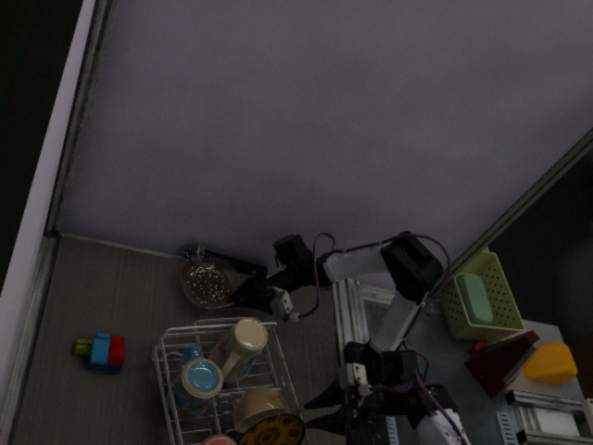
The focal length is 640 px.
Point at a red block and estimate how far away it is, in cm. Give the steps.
Position in the image: (119, 349)
Edge pixels: (115, 365), (118, 336)
Size in pixels = √((118 − 115)² + (365 − 336)²) = 29 px
Actual size ≈ 6.3 cm
Distance from the camera = focal length × actual size / size in pixels = 640 × 6.3 / 29 = 139.0 cm
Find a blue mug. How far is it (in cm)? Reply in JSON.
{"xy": [200, 394], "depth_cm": 121.0}
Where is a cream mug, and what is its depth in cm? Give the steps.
Position in the image: (233, 361)
Edge pixels: (224, 336), (253, 362)
Size in pixels = √((253 − 224)² + (362 − 336)²) = 39 px
Actual size ≈ 8.2 cm
Distance from the camera = focal length × actual size / size in pixels = 640 × 8.2 / 39 = 134.6 cm
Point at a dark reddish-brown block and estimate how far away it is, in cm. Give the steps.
Position in the image: (493, 375)
Edge pixels: (477, 381), (536, 334)
Size in pixels = √((536 − 477)² + (381 − 334)²) = 75 px
Actual size ≈ 21.0 cm
Distance from the camera = focal length × actual size / size in pixels = 640 × 21.0 / 75 = 179.2 cm
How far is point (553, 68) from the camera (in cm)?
126.0
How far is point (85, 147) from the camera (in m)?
1.34
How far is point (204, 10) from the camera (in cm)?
111.2
